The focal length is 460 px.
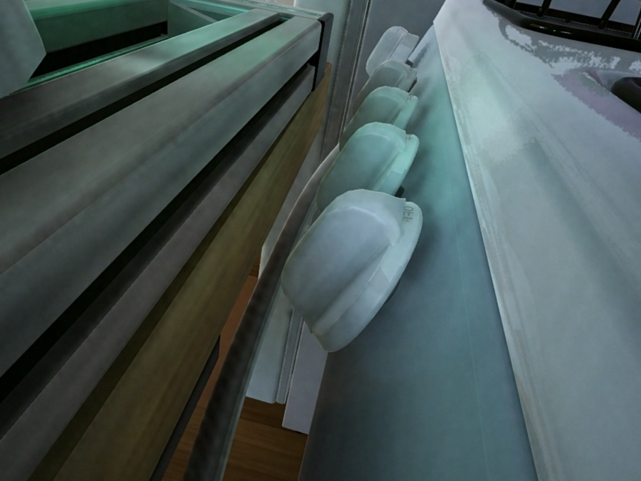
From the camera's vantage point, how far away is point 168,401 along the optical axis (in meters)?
0.12

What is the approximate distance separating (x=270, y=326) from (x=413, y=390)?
78.7 centimetres

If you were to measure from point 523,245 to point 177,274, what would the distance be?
7.8 cm

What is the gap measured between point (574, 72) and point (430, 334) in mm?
111

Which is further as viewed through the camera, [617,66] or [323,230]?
[617,66]

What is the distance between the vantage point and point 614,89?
15.1 cm

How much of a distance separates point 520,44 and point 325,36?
10.5 centimetres

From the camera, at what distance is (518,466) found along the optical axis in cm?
6.5

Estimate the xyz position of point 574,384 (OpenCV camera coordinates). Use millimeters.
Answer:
(33, 19, 61)

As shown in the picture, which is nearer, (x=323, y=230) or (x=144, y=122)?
(x=144, y=122)

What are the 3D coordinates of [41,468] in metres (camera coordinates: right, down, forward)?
(-0.043, 0.035, 0.070)

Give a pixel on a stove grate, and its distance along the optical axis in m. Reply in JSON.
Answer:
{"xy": [608, 40], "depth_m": 0.252}

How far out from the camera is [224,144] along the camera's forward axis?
12.2 centimetres

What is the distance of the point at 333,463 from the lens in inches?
4.54

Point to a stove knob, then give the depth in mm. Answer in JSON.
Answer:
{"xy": [334, 261], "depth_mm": 140}

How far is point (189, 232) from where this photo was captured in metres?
0.11

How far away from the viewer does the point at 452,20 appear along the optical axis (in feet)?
1.12

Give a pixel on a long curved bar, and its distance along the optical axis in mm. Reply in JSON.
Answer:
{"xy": [240, 359], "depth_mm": 228}

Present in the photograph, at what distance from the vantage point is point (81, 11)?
0.591ft

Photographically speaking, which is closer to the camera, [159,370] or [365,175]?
[159,370]
